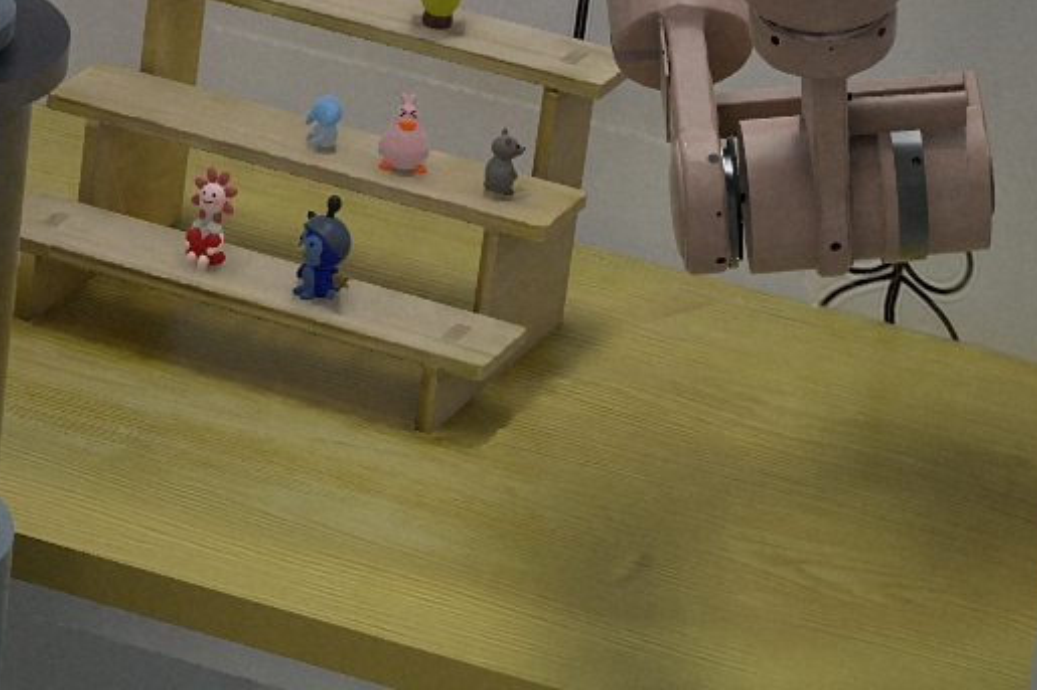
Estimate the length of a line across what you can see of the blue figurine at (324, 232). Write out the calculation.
Physical size ≈ 5.4 cm
Endpoints: (319, 297), (328, 197)
Apparent size = sqrt((328 - 319)^2 + (297 - 197)^2) = 100 px
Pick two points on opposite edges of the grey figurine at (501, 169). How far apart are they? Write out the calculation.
Physical size ≈ 3.3 cm
Endpoints: (495, 193), (511, 136)
Apparent size = sqrt((511 - 495)^2 + (193 - 136)^2) = 59 px
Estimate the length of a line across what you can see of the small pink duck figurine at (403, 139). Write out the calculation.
Physical size ≈ 4.1 cm
Endpoints: (403, 93), (403, 168)
Apparent size = 168 - 93 = 75 px
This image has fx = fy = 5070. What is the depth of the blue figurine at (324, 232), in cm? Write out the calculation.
Depth = focal length * physical size / apparent size = 5070 * 5.4 / 100 = 273.8 cm
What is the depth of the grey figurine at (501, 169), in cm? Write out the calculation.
Depth = focal length * physical size / apparent size = 5070 * 3.3 / 59 = 283.6 cm
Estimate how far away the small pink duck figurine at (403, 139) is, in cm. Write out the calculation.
Depth = focal length * physical size / apparent size = 5070 * 4.1 / 75 = 277.2 cm
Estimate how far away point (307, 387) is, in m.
2.697
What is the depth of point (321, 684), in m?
2.499
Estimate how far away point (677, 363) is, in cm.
279.0
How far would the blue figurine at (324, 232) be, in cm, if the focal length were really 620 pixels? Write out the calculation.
Depth = focal length * physical size / apparent size = 620 * 5.4 / 100 = 33.5 cm
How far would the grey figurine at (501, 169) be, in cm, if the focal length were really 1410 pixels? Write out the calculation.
Depth = focal length * physical size / apparent size = 1410 * 3.3 / 59 = 78.9 cm
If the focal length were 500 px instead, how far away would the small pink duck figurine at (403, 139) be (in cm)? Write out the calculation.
Depth = focal length * physical size / apparent size = 500 * 4.1 / 75 = 27.3 cm
